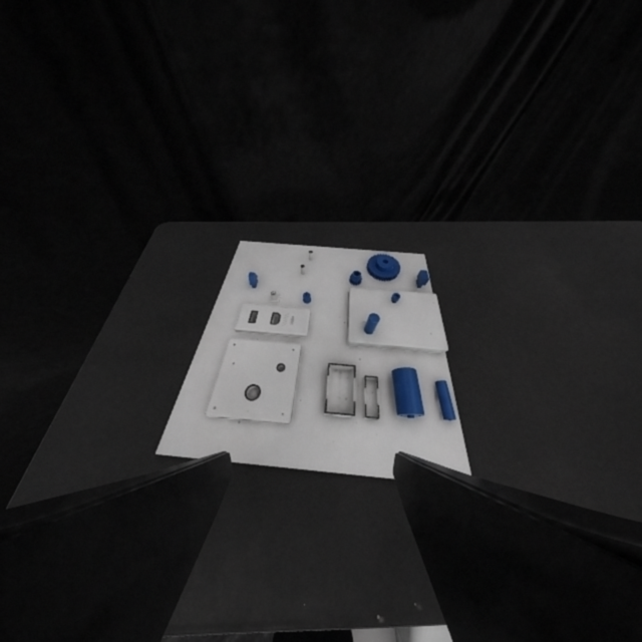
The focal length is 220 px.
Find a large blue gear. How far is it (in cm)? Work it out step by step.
Pixel: (379, 267)
Opposite edges: (368, 262), (399, 272)
Apparent size = √((399 − 368)² + (272 − 262)²) = 33 px
Physical size ≈ 6.1 cm
Depth = focal length × physical size ÷ apparent size = 220 × 6.1 ÷ 33 = 40.7 cm
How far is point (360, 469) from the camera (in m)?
0.259
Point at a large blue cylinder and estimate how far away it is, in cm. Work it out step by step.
Pixel: (413, 402)
Opposite edges: (404, 367), (411, 418)
Apparent size = √((411 − 404)² + (418 − 367)²) = 51 px
Physical size ≈ 6.3 cm
Depth = focal length × physical size ÷ apparent size = 220 × 6.3 ÷ 51 = 27.2 cm
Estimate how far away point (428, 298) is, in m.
0.370
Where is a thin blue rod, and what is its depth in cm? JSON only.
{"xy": [444, 407], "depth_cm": 28.4}
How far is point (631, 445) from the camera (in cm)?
28.2
